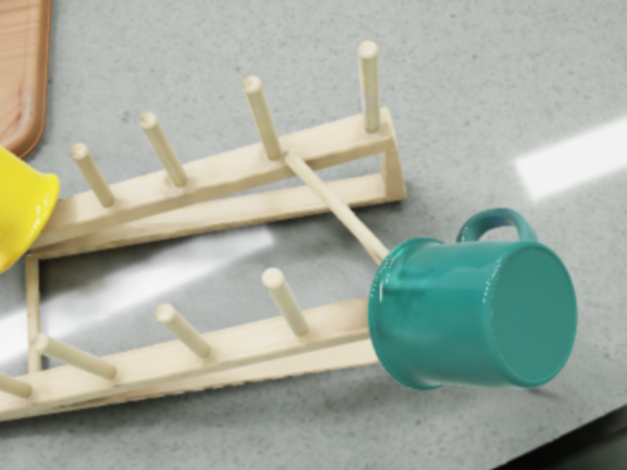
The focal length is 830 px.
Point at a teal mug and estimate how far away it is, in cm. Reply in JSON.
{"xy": [505, 304], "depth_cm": 36.5}
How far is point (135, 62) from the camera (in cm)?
61.5
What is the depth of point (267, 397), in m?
0.529
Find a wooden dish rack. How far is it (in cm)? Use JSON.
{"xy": [87, 214], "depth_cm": 51.9}
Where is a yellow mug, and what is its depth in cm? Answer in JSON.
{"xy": [0, 208], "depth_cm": 48.6}
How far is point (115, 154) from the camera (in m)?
0.592
